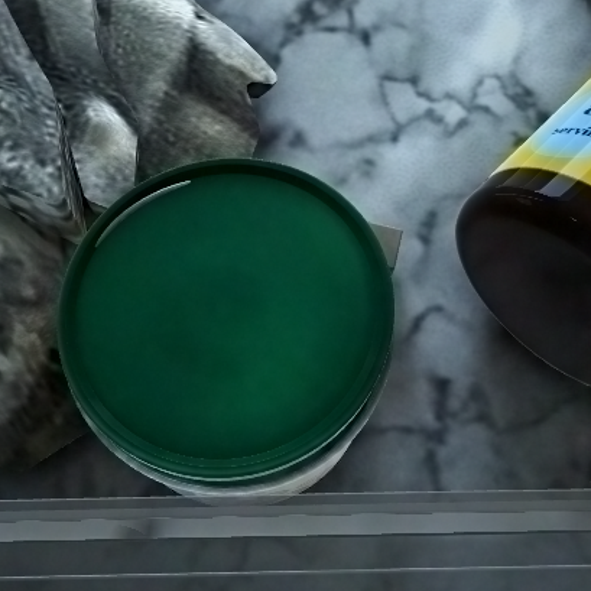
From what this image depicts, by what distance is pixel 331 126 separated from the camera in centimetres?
29.7

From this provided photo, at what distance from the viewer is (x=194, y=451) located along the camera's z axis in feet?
0.614

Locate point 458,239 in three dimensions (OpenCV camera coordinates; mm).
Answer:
(50, -17, 248)

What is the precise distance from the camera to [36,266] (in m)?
0.221

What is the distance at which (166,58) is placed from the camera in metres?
0.274

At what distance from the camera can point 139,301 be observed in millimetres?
204

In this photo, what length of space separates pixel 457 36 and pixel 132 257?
0.172 metres

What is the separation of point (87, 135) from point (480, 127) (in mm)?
145

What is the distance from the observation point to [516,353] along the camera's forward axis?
0.271 m

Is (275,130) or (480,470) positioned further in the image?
(275,130)

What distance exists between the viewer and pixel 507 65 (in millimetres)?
307

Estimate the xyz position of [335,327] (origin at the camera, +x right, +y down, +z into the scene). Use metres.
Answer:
(0.010, 0.008, 0.197)

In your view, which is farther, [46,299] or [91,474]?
[91,474]

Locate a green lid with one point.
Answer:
(211, 298)

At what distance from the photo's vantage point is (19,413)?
0.229 meters

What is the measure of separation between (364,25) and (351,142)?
0.168 ft

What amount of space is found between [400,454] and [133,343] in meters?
0.103

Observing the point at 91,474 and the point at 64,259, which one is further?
the point at 91,474
